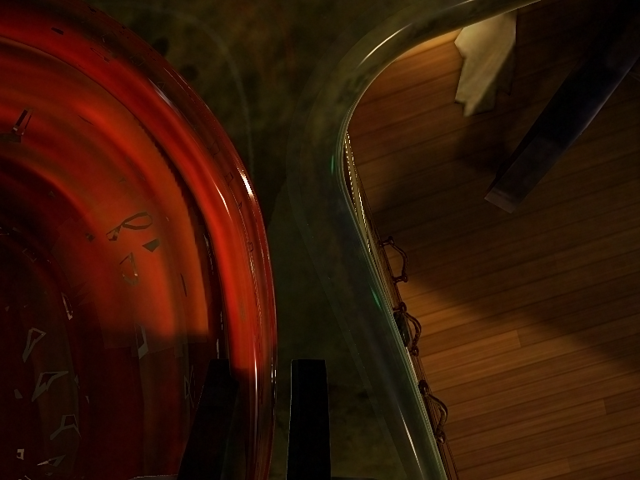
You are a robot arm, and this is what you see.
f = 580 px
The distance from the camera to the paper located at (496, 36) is 109 centimeters.
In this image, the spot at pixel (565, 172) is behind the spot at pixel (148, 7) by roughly 100 centimeters.
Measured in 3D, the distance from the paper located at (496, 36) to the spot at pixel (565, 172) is 32 centimeters.
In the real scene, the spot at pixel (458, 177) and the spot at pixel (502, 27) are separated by 30 centimeters, point to point.
